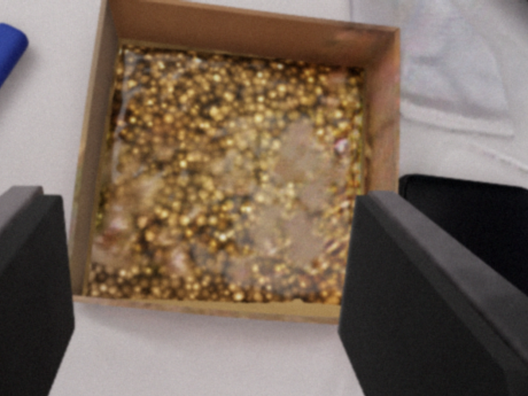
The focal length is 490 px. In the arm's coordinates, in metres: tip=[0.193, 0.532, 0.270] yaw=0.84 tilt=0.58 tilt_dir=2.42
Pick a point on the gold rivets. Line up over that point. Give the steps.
Gold rivets: at (270, 139)
Spot straight below the gripper: (202, 295)
Gap right in the image: about 0.036 m
Gap up in the image: about 0.082 m
Image right, in the arm's axes = (cos(yaw), sin(yaw)) = (cos(0.84), sin(0.84)) = (0.667, 0.745)
Image up, in the arm's axes = (-sin(yaw), cos(yaw)) = (-0.745, 0.667)
Move = gap right * image right + gap up * image up = 0.036 * (0.667, 0.745) + 0.082 * (-0.745, 0.667) = (-0.037, 0.082) m
New position = tip + move = (0.193, 0.532) + (-0.037, 0.082) = (0.156, 0.614) m
Distance to move = sqrt((-0.037)^2 + 0.082^2) = 0.090 m
Lined up before the move (within 0.02 m)? 0.090 >= 0.02, so no
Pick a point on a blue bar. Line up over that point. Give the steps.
Blue bar: at (12, 47)
Spot straight below the gripper: (202, 295)
Gap right in the image: about -0.100 m
Gap up in the image: about 0.127 m
Image right, in the arm's axes = (cos(yaw), sin(yaw)) = (cos(0.84), sin(0.84)) = (0.667, 0.745)
Image up, in the arm's axes = (-sin(yaw), cos(yaw)) = (-0.745, 0.667)
Move = gap right * image right + gap up * image up = -0.100 * (0.667, 0.745) + 0.127 * (-0.745, 0.667) = (-0.161, 0.010) m
New position = tip + move = (0.193, 0.532) + (-0.161, 0.010) = (0.032, 0.542) m
Distance to move = sqrt((-0.161)^2 + 0.010^2) = 0.161 m
Lined up before the move (within 0.02 m)? 0.161 >= 0.02, so no
